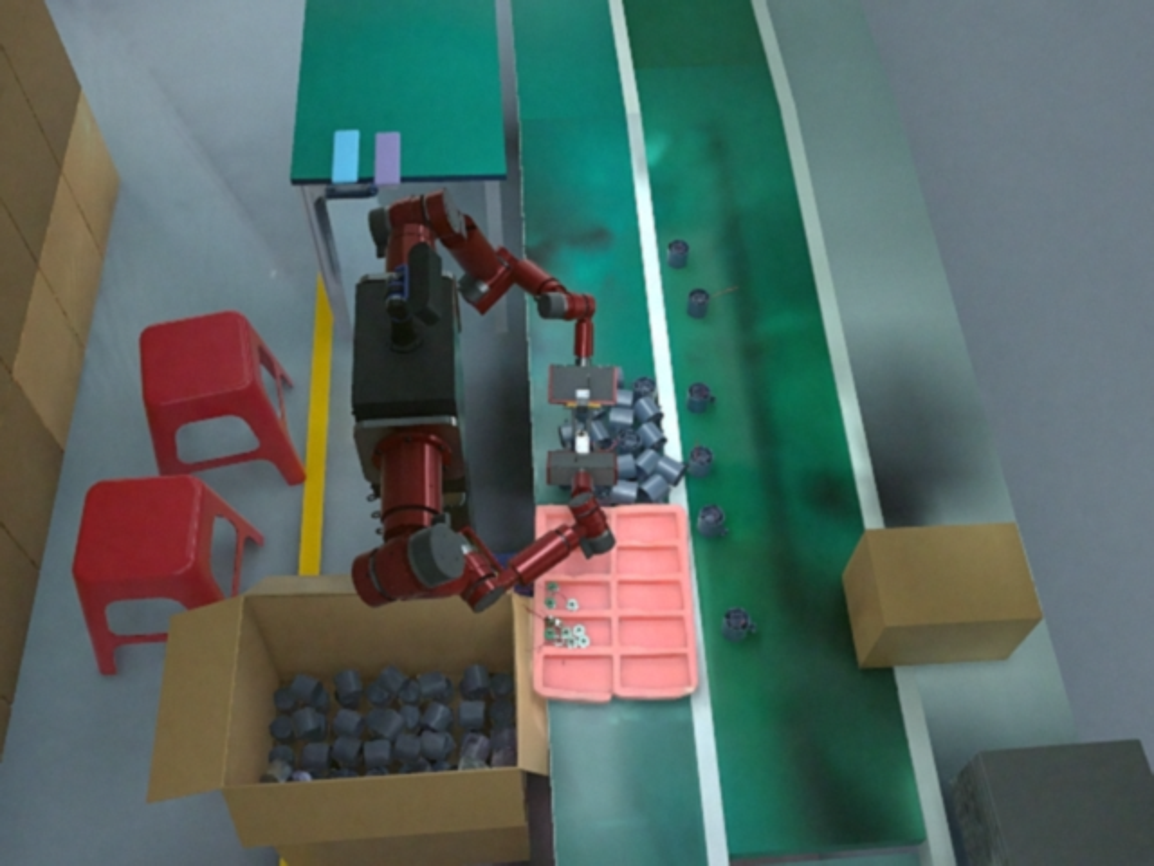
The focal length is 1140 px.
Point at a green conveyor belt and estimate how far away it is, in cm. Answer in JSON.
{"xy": [788, 700], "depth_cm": 228.4}
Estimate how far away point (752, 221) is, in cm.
303.4
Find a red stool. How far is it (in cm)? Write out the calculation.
Position in the image: (175, 534)
Edges: (78, 597), (225, 500)
Span in pixels = sqrt((225 - 78)^2 + (597 - 500)^2) = 176 px
True span: about 42.0 cm
Depth = focal length * true span / span in pixels = 1140 * 42.0 / 176 = 272.0 cm
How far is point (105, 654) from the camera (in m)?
2.94
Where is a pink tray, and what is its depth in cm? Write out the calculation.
Position in the image: (626, 626)
Edges: (533, 608), (692, 599)
Span in pixels = sqrt((692 - 533)^2 + (608 - 599)^2) = 159 px
True span: about 32.9 cm
Depth = focal length * true span / span in pixels = 1140 * 32.9 / 159 = 235.9 cm
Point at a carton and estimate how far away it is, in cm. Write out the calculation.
Position in the image: (979, 576)
Edges: (845, 600), (1034, 588)
Span in pixels = sqrt((1034 - 845)^2 + (600 - 588)^2) = 189 px
True span: about 36.5 cm
Depth = focal length * true span / span in pixels = 1140 * 36.5 / 189 = 220.2 cm
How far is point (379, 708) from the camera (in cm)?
260.5
